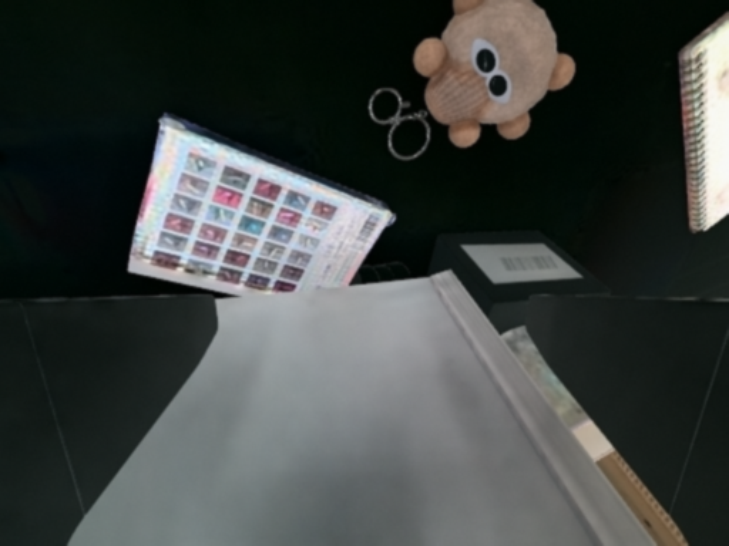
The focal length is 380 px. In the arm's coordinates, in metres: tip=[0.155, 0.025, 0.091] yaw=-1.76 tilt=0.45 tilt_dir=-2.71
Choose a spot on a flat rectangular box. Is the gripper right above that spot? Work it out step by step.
Flat rectangular box: at (268, 216)
Going straight down, the gripper lands at: (294, 125)
Gap right in the image ≈ -0.024 m
Gap up in the image ≈ -0.049 m
Image right, in the arm's axes = (cos(yaw), sin(yaw)) = (cos(-1.76), sin(-1.76)) = (-0.188, -0.982)
Image up, in the arm's axes = (-sin(yaw), cos(yaw)) = (0.982, -0.188)
Move = gap right × image right + gap up × image up = -0.024 × (-0.188, -0.982) + (-0.049) × (0.982, -0.188) = (-0.044, 0.033) m
Target = tip + move = (0.155, 0.025) + (-0.044, 0.033) = (0.111, 0.058) m
Distance to move = √((-0.044)² + 0.033²) = 0.055 m
Lined up (within 0.02 m)? 0.055 ≥ 0.02, so no
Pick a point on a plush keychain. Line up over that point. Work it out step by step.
Plush keychain: at (513, 59)
Going straight down, the gripper lands at: (294, 125)
Gap right in the image ≈ 0.109 m
Gap up in the image ≈ 0.038 m
Image right, in the arm's axes = (cos(yaw), sin(yaw)) = (cos(-1.76), sin(-1.76)) = (-0.188, -0.982)
Image up, in the arm's axes = (-sin(yaw), cos(yaw)) = (0.982, -0.188)
Move = gap right × image right + gap up × image up = 0.109 × (-0.188, -0.982) + 0.038 × (0.982, -0.188) = (0.017, -0.114) m
Target = tip + move = (0.155, 0.025) + (0.017, -0.114) = (0.172, -0.089) m
Distance to move = √(0.017² + (-0.114)²) = 0.115 m
Already lined up (within 0.02 m)? 0.115 ≥ 0.02, so no
